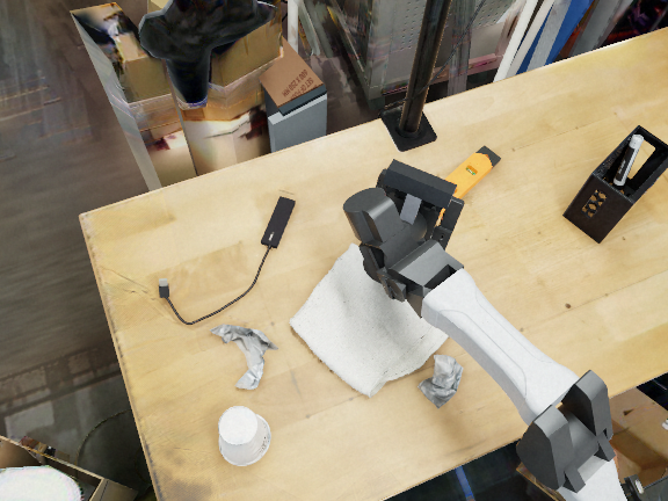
**Question:** What's the z-distance of the black usb hub @ column 285, row 207 from the camera?
**Answer:** 1087 mm

**Question:** The white paper cup @ column 248, row 443 is how far from the black pen holder @ column 617, row 204?
**Answer:** 649 mm

**Question:** How far away from the viewer does the white paper cup @ column 248, row 443 sit?
**Answer:** 841 mm

